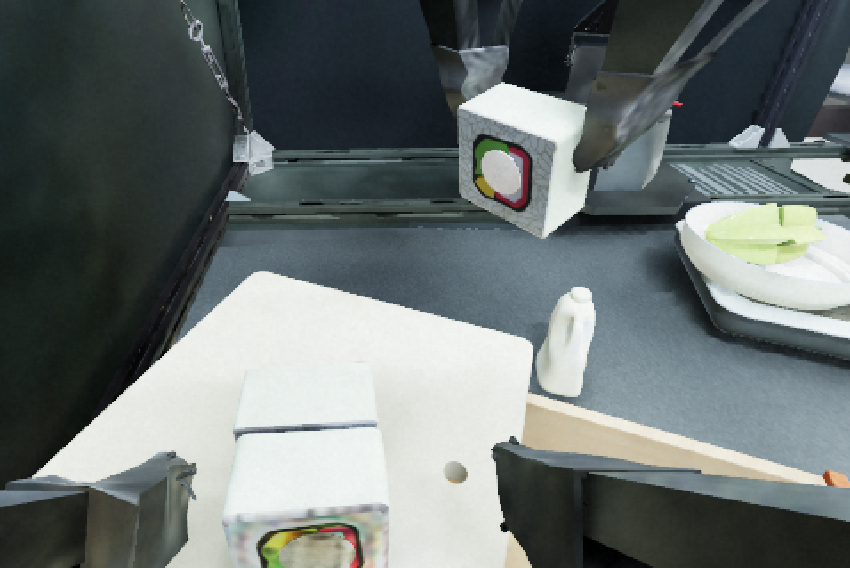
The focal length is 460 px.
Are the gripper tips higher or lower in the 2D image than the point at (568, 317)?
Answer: lower
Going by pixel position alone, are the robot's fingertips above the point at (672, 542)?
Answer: yes
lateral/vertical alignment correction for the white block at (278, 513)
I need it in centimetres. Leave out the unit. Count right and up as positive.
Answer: (-1.4, -1.1)
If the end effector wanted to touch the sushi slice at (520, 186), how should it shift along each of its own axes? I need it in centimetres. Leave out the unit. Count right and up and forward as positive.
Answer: (+5.3, +6.4, +5.4)
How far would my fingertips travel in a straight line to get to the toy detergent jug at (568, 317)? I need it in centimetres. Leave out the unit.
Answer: 23.9
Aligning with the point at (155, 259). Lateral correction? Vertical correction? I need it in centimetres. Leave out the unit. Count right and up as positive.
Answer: (-16.8, +2.8)
